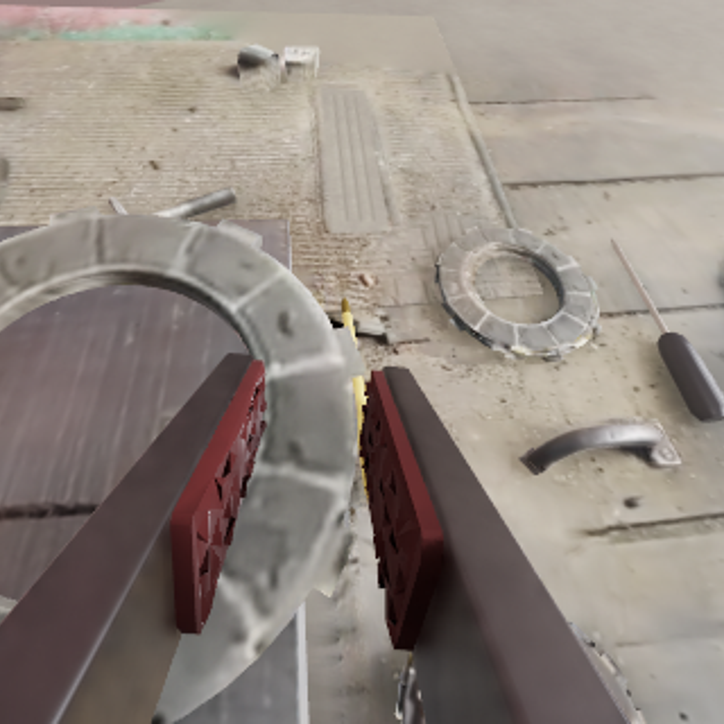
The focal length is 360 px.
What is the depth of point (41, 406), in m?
0.11
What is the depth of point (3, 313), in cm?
8.1
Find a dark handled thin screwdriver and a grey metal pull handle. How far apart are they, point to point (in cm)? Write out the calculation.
Dark handled thin screwdriver: at (702, 403), depth ≈ 20.6 cm
Grey metal pull handle: at (571, 444), depth ≈ 18.7 cm
Difference across the image ≈ 9.2 cm
Depth difference = 20.6 - 18.7 = 1.9 cm
Distance = √(difference across the image² + depth difference²) = √(9.2² + 1.9²) = 9.4 cm
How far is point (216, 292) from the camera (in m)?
0.09
